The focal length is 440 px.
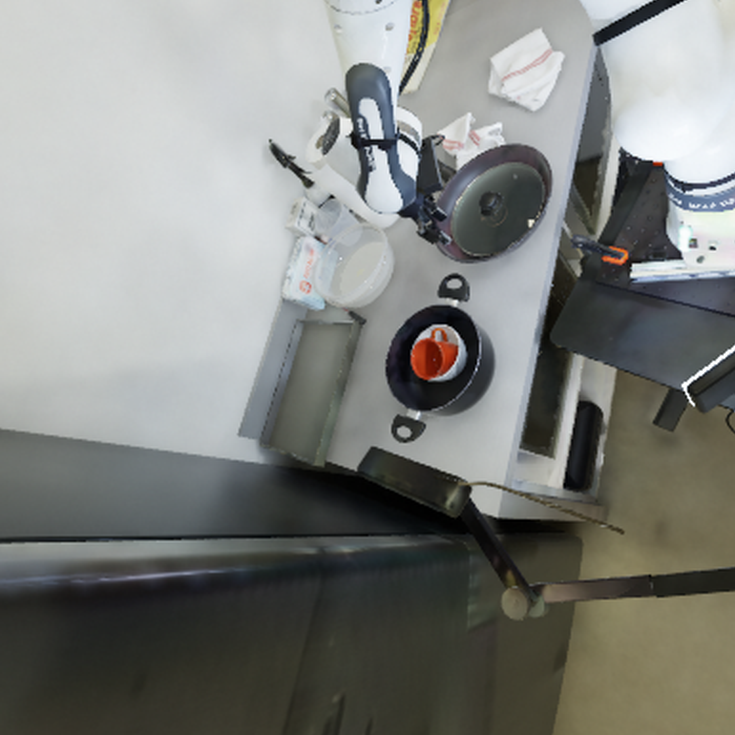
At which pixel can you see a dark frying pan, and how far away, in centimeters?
(506, 151), 103.6 centimeters

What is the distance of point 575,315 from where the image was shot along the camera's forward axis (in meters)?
0.811

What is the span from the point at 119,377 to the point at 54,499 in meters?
0.575

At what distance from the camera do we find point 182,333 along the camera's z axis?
120.5cm

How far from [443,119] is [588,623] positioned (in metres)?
1.713

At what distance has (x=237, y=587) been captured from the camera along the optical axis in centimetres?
51.8

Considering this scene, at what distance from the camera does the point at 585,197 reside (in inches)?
46.61

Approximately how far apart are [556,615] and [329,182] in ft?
4.647

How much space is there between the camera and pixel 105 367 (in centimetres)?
109.0

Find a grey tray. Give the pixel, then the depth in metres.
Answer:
(306, 378), 1.357 metres

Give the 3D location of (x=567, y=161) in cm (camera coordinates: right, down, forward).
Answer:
(47.2, -47.7, 96.4)

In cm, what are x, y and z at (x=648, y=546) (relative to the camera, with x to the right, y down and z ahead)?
(95.5, 59.8, 139.3)

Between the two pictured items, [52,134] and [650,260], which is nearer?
[650,260]

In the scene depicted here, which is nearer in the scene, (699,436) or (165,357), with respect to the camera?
(165,357)

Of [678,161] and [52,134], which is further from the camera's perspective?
[52,134]

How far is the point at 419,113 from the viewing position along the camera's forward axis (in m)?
1.367

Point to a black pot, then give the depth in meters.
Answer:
[432,396], 1.033 meters

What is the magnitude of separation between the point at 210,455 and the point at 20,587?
925 millimetres

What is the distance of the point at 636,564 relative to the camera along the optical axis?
140.3 centimetres

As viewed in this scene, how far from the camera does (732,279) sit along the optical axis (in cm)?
64.4
